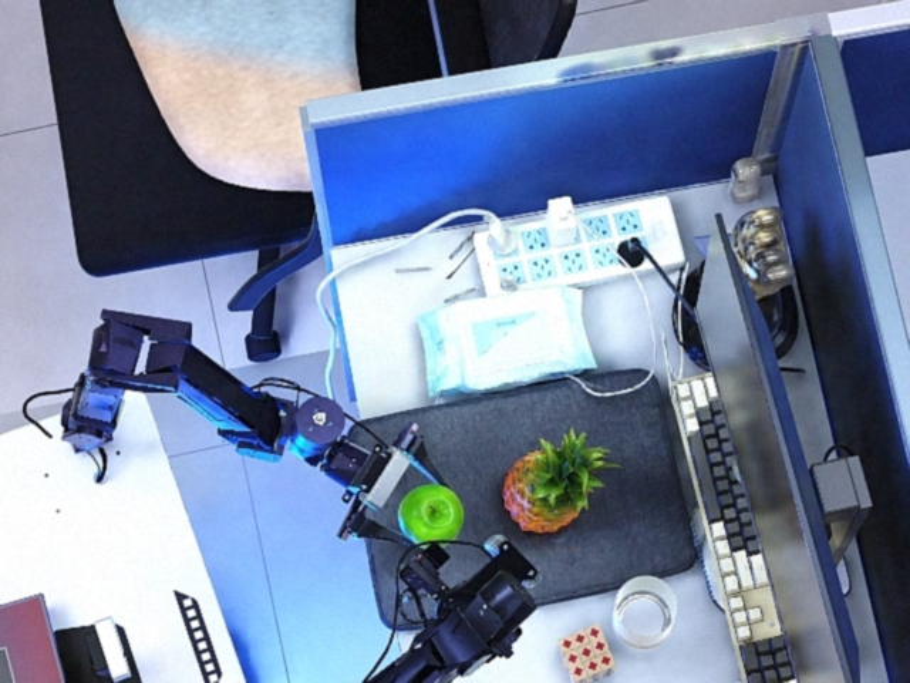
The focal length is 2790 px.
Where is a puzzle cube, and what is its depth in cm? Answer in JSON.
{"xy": [579, 659], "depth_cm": 349.5}
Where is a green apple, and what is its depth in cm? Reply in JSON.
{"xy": [441, 515], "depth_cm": 345.1}
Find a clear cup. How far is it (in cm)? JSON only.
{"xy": [637, 618], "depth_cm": 356.2}
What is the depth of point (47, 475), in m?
3.627
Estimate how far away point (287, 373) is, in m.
4.440
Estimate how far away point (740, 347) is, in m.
3.211
